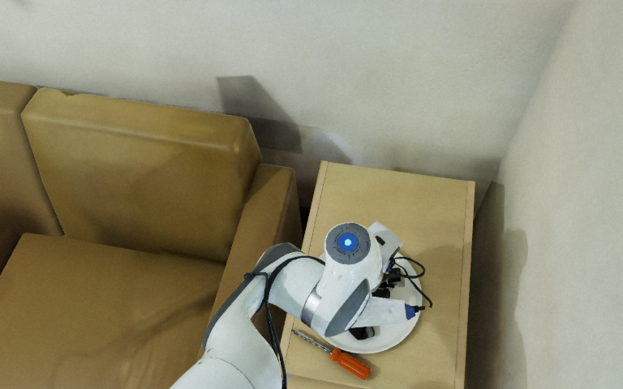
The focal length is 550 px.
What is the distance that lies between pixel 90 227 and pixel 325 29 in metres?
0.894

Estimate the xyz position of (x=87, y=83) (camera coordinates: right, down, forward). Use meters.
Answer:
(-0.684, -0.337, 1.668)

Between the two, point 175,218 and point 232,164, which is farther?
point 175,218

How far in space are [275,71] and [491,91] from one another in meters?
0.556

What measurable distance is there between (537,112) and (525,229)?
277 mm

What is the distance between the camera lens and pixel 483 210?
1.756 m

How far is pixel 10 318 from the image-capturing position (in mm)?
1535

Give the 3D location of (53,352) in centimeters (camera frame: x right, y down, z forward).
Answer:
(-69.7, 42.6, 147.6)

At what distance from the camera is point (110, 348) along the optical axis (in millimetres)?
1472

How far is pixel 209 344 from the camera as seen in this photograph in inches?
27.72

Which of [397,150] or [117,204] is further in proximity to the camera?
[397,150]

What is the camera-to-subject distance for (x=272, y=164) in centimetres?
185.1

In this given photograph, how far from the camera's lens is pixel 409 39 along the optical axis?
1.274 m

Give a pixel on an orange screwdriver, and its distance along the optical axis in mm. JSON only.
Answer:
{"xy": [350, 361], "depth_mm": 1137}

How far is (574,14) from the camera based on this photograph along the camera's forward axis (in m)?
1.089

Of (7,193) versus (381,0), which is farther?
(7,193)

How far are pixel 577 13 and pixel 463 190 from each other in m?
0.474

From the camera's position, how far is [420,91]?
1.415 meters
